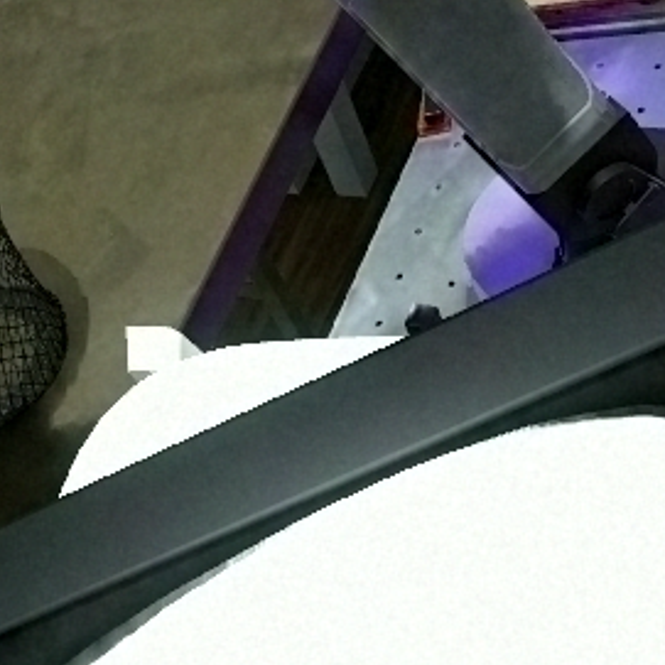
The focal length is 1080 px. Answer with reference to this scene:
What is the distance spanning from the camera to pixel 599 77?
83.0cm

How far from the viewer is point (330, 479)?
114mm

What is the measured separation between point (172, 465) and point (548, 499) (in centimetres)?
4.1

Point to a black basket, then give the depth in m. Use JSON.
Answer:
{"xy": [42, 357], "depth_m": 0.691}

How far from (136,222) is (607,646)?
0.67 meters

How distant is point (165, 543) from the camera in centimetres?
11.6

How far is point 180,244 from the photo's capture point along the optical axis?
71.5 centimetres

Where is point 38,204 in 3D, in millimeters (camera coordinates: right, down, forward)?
(-215, -92, 782)

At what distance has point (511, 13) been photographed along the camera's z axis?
49.6 cm

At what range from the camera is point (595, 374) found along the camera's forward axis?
0.365 feet

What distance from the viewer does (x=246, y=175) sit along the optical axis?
731mm

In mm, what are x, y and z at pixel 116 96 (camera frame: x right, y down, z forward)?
(-163, -175, 821)

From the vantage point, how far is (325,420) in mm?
118

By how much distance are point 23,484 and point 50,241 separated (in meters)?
0.19
